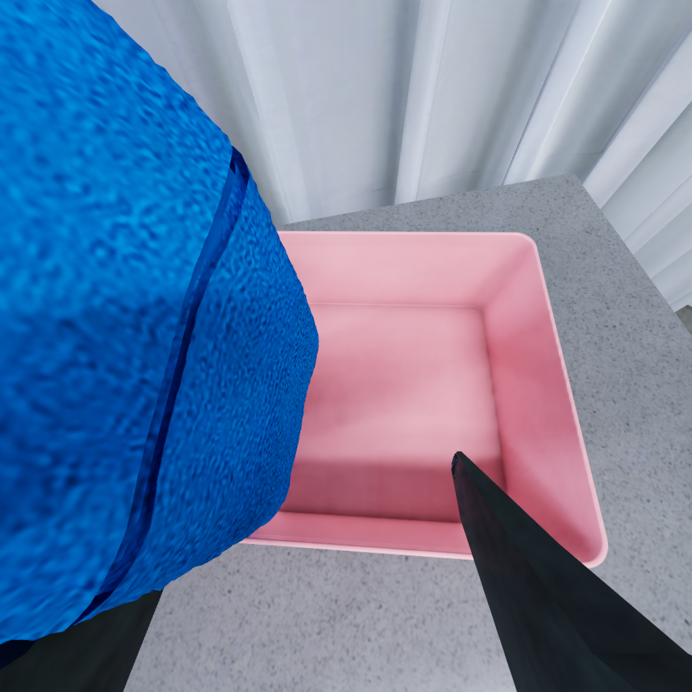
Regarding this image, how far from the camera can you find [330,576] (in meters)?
0.261

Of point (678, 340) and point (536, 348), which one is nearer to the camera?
point (536, 348)

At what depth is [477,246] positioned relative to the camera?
0.283 m

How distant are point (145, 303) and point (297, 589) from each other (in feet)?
0.931

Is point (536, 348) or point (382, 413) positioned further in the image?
point (382, 413)

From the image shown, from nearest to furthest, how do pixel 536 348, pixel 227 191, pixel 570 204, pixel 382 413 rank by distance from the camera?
pixel 227 191 → pixel 536 348 → pixel 382 413 → pixel 570 204

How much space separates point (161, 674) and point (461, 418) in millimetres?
311

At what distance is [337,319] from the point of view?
35.7 centimetres

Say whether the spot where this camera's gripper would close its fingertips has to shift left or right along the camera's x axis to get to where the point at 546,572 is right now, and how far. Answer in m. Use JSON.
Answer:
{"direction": "right", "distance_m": 0.049}

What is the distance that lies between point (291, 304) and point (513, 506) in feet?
0.309

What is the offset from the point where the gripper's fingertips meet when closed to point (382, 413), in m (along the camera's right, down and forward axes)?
(0.042, 0.026, 0.200)

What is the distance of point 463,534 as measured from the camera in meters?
0.227

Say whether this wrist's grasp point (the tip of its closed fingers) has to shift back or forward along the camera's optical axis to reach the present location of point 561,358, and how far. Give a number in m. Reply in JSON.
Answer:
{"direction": "forward", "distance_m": 0.110}

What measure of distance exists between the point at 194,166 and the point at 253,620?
1.030 ft

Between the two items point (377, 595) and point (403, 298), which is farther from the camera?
point (403, 298)

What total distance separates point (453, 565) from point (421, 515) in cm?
4.2

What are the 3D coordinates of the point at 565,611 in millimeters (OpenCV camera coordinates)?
(42, 51, 61)

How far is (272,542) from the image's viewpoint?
0.184 m

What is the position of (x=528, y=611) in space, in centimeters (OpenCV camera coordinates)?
(4.1, 5.9, 7.2)

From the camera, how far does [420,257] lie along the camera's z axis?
11.74 inches

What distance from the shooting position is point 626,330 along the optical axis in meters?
0.338

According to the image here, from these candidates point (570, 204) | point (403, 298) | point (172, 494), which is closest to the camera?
point (172, 494)

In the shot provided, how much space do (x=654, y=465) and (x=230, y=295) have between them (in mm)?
380

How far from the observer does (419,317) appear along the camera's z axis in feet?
1.159

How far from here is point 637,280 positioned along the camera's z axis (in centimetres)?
36.2

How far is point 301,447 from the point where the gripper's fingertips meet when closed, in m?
0.202

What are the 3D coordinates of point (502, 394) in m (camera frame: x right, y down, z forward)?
(0.144, 0.045, 0.297)
